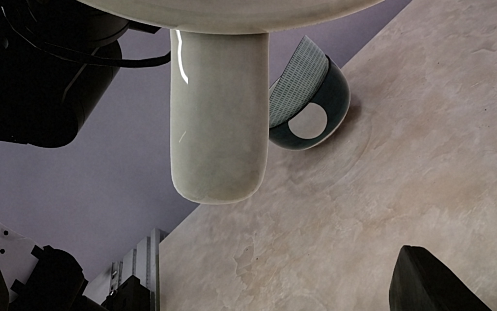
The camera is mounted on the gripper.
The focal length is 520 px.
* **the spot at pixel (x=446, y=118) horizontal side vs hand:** right
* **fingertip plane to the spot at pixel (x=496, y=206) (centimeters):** 20.8
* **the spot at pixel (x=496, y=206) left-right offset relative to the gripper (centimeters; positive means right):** +18.2
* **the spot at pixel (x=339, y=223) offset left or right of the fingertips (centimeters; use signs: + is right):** +9.2
